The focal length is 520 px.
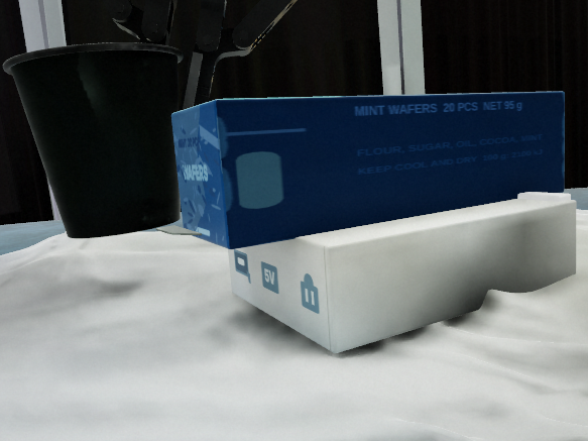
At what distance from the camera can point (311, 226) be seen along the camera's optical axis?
0.195 meters

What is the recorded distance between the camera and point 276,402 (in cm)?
14.7

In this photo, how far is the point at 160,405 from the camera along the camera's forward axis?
0.477 ft

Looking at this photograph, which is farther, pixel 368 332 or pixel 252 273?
pixel 252 273

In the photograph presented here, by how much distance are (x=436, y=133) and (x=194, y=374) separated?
138mm

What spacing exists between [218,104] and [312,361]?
0.299 ft

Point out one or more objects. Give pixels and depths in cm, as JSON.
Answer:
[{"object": "black cup", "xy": [107, 118], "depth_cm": 24.9}, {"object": "blue cookie box", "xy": [309, 141], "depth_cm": 19.2}, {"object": "white box", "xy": [525, 234], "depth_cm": 21.9}]

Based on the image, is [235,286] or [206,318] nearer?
[206,318]

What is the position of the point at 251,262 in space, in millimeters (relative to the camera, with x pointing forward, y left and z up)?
(234, 19, -19)

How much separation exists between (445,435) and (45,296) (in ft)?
0.797

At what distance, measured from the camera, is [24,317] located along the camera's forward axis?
0.258 metres

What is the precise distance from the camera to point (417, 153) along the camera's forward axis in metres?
0.217

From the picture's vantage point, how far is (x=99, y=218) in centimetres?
26.1

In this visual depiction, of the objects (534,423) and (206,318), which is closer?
(534,423)

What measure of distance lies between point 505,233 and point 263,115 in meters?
0.111

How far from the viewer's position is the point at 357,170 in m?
0.203

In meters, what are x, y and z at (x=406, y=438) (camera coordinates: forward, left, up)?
(0.119, -0.026, -0.050)

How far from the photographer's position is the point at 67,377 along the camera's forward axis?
0.176 m
